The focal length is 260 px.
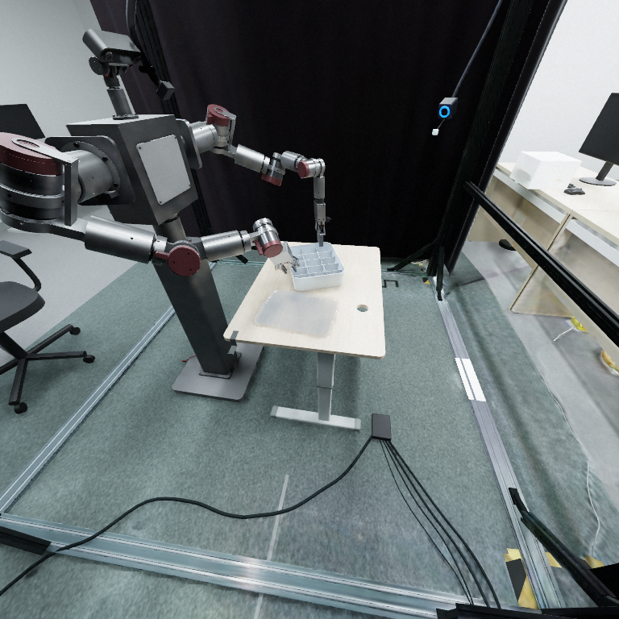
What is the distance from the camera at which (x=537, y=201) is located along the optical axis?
1.759 metres

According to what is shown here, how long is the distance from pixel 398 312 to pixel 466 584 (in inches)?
55.73

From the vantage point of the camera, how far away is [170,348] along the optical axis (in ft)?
5.699

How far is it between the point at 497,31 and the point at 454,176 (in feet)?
2.498

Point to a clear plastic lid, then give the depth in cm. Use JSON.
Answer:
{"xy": [306, 317], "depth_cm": 103.8}

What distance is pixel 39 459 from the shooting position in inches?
47.63

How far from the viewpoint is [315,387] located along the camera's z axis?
1.491 m

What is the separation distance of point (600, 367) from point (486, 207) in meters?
1.169

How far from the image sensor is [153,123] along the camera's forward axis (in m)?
0.805

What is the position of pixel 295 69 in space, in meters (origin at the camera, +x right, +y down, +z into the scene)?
(-0.090, -1.529, 1.671)

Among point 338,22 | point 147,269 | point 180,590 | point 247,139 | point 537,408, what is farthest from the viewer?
point 147,269

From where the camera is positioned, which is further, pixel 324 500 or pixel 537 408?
pixel 537 408

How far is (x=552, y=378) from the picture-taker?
59.21 inches

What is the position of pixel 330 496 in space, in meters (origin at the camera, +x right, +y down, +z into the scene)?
(0.086, 0.780, 1.096)

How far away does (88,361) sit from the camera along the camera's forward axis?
5.398ft

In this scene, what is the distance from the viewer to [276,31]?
158.8 cm

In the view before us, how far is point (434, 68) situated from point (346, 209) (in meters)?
0.998

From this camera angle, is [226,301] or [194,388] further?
[226,301]
